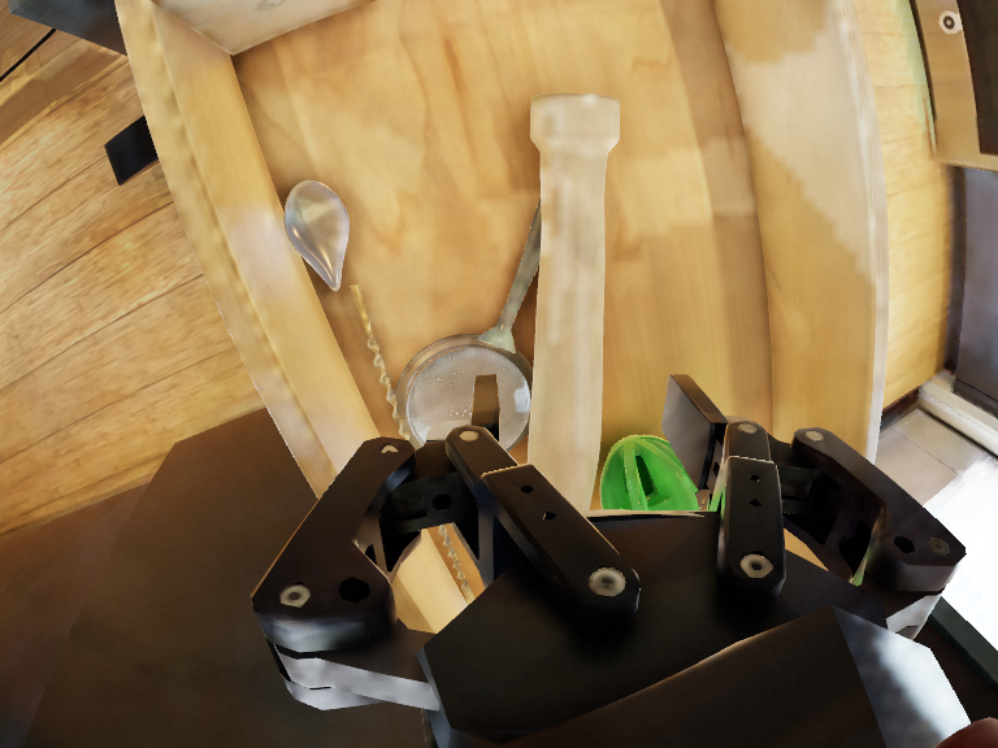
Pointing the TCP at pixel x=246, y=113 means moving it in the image up.
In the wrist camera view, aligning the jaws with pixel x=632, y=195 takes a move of 0.041 meters right and 0.062 meters up.
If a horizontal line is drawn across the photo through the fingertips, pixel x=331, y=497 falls below it.
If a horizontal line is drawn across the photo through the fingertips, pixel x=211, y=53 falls above it.
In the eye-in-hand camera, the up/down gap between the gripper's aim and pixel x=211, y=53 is 0.132 meters up.
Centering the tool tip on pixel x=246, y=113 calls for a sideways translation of 0.141 meters left.
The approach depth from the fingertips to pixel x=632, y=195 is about 0.107 meters.
